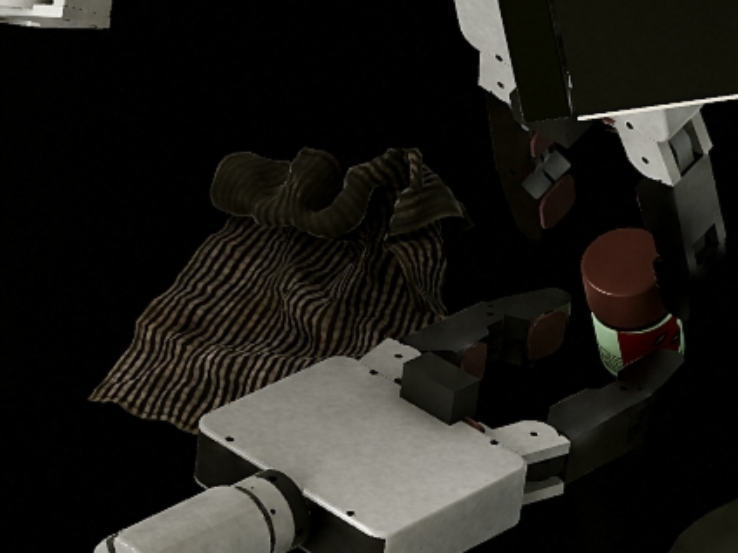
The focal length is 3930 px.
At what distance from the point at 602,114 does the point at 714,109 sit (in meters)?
1.12

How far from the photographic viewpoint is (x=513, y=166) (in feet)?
7.68

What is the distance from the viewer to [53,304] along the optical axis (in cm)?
255.8

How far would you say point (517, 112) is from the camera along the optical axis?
2237 millimetres

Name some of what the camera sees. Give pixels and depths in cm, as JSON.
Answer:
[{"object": "spatula", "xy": [705, 545], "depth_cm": 234.1}]

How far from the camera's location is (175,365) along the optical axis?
2.50 meters

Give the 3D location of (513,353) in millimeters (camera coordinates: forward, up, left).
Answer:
(2398, -47, -88)

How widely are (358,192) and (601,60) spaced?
3.535ft

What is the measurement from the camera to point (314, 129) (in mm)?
2617

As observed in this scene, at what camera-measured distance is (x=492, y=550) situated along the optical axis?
236.9 centimetres

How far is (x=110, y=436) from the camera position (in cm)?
247.7

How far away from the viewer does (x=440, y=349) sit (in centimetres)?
234.1

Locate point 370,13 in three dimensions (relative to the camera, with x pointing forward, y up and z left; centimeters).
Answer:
(267.8, 17.9, -0.1)
